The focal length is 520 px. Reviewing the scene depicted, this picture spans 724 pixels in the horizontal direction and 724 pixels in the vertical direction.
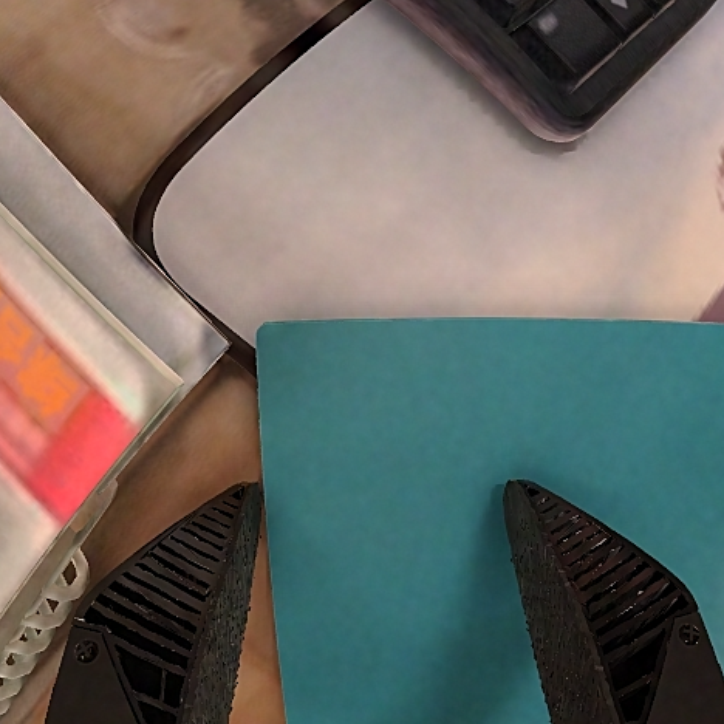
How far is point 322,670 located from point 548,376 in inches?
3.88

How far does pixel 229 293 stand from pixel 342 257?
0.028 m

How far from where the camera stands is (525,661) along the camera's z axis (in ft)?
0.442

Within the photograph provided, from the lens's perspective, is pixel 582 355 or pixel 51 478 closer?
pixel 51 478

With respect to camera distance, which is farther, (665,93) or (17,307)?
(665,93)

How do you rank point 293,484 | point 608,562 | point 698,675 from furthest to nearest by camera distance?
point 293,484 → point 608,562 → point 698,675

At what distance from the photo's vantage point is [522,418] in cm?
12.9

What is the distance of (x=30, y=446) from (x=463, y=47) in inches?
5.21

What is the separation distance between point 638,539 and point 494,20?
0.507 ft

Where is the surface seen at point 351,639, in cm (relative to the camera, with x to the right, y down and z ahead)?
(-0.2, 7.2, 12.3)

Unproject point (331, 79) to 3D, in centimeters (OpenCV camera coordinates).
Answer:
(-0.7, -7.3, 12.1)

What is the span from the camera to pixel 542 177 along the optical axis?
0.439 ft

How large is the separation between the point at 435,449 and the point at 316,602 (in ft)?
0.160

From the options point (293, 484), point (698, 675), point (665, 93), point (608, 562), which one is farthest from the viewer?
point (665, 93)

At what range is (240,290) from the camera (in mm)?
119

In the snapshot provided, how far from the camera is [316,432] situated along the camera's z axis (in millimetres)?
118

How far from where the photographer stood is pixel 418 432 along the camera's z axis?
123 mm

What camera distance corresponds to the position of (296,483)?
0.118 meters

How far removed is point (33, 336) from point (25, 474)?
22 millimetres

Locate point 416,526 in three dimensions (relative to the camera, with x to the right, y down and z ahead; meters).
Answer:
(0.014, 0.041, 0.125)

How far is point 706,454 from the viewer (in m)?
0.145

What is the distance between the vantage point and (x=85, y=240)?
98 mm
